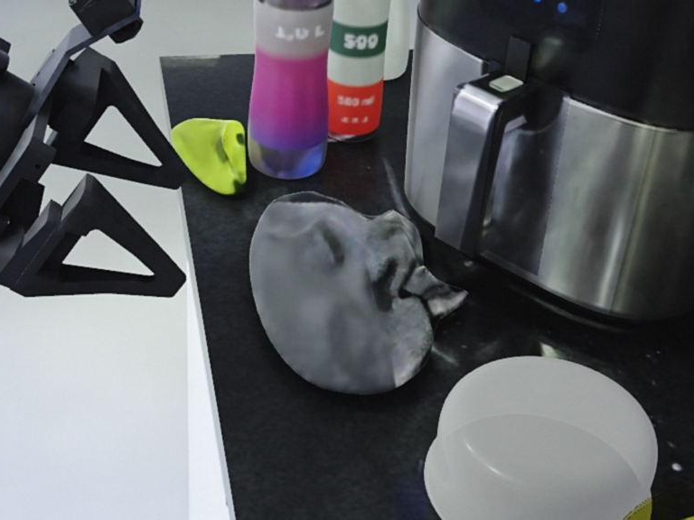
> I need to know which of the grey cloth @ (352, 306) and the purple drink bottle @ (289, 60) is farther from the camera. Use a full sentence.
Between the grey cloth @ (352, 306) and the purple drink bottle @ (289, 60), the greater distance from the camera belongs to the purple drink bottle.
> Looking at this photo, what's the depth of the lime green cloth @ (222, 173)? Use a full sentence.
Along the camera's viewing axis, the lime green cloth @ (222, 173) is 42.8 inches out.
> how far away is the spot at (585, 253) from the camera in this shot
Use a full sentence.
The distance from the camera to the spot at (585, 253) comes out to 36.4 inches.
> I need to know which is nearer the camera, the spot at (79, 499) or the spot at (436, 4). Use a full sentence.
Comparing how far the spot at (79, 499) and the spot at (436, 4) are from the camera, the nearer is the spot at (436, 4).
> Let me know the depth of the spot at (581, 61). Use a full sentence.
Looking through the camera, the spot at (581, 61) is about 33.6 inches away.
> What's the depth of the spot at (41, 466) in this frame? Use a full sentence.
The camera is separated from the spot at (41, 466) by 77.4 inches.
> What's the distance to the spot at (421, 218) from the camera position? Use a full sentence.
The distance from the camera to the spot at (421, 218) is 41.5 inches.
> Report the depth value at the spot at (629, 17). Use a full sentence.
The z-distance from the camera to the spot at (629, 17) is 32.2 inches.
